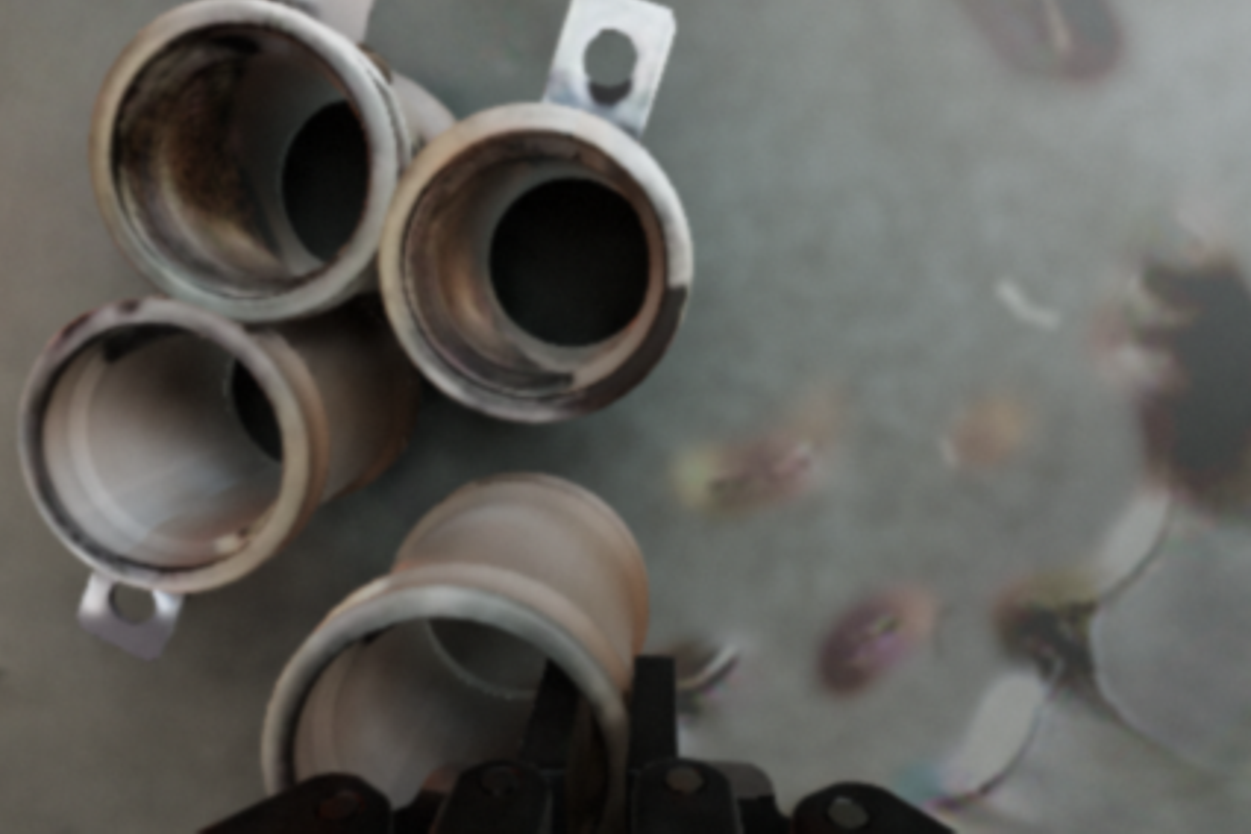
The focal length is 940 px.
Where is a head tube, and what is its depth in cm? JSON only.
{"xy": [441, 309], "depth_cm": 18.0}
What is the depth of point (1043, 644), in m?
0.25
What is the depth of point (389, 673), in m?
0.18
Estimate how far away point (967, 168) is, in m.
0.23
